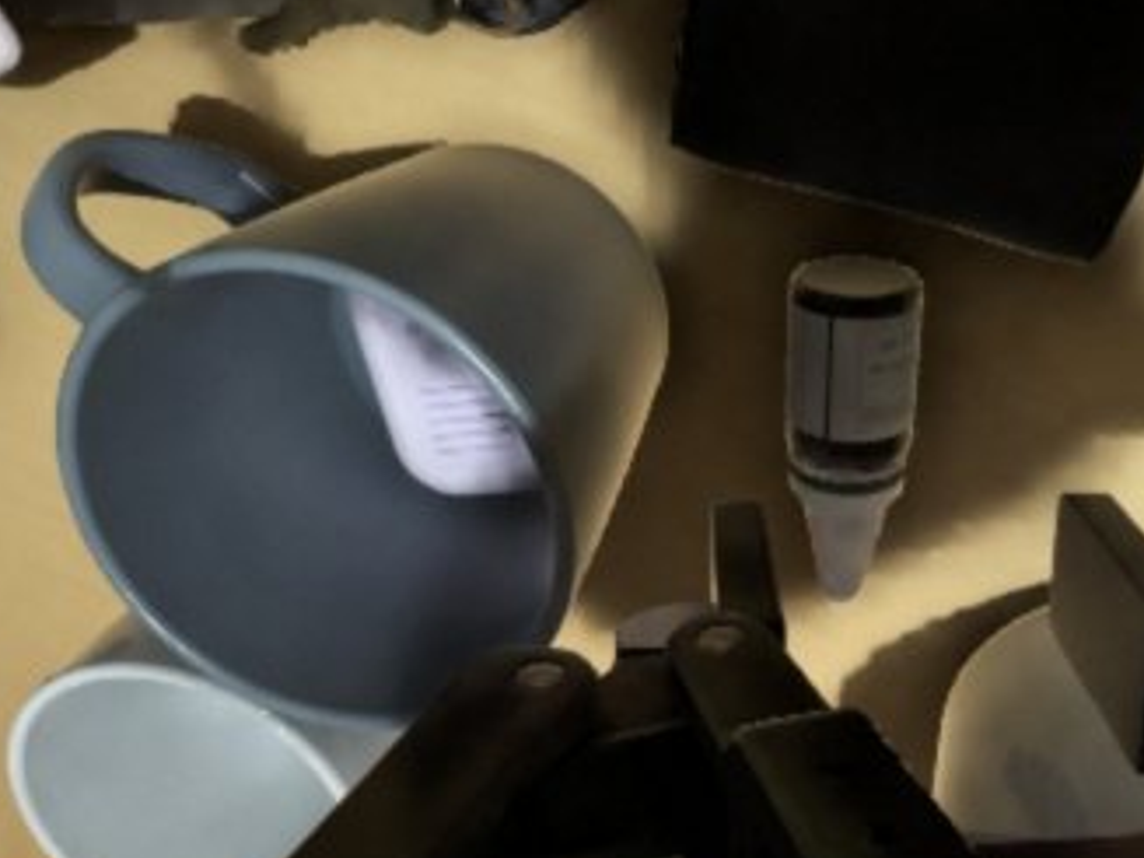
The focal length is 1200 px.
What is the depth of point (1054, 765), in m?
0.217
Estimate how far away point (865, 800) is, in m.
0.091
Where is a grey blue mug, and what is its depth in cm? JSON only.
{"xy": [229, 414], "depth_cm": 23.3}
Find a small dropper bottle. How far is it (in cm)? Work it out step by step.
Pixel: (865, 400)
Opposite edges: (855, 256), (855, 472)
Size in the image = 472 − 256 = 216 px
Actual size ≈ 4.4 cm
Distance from the camera = focal length × actual size ÷ size in the image = 1200 × 4.4 ÷ 216 = 24.4 cm
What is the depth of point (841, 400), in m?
0.233
